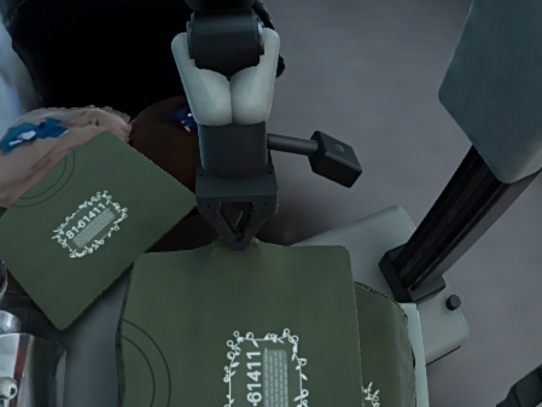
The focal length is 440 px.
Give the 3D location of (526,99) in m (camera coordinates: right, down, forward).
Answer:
(0.298, -0.127, 0.442)

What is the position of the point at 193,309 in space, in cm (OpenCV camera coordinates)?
(-7.7, 10.6, 42.4)

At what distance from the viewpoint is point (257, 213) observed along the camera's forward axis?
362mm

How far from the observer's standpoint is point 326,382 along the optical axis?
1.310 ft

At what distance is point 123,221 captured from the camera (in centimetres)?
62.9

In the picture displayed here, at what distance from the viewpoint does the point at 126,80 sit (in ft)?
3.620

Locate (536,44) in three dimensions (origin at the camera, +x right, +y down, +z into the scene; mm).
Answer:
(292, -177, 398)

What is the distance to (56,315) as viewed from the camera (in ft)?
1.798

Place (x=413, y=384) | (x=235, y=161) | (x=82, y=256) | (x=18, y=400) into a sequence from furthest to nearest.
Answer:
(x=82, y=256) → (x=413, y=384) → (x=18, y=400) → (x=235, y=161)

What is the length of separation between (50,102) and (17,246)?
683mm

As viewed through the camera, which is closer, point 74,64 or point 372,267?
point 74,64

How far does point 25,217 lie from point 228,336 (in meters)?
0.426

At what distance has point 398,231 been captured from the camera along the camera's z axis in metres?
1.298

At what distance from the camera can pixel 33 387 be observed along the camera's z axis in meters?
0.424

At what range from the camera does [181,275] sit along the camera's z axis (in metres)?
0.439

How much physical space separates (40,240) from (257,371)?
16.34 inches

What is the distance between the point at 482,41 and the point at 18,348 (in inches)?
26.08

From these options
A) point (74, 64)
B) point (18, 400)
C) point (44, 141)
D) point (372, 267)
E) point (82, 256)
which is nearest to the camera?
point (18, 400)

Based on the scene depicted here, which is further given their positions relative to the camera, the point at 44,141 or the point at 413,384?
the point at 44,141

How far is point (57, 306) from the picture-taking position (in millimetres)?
554

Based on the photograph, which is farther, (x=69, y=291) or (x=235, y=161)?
(x=69, y=291)

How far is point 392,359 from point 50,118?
95.9 centimetres

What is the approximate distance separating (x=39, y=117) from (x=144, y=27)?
1.199ft
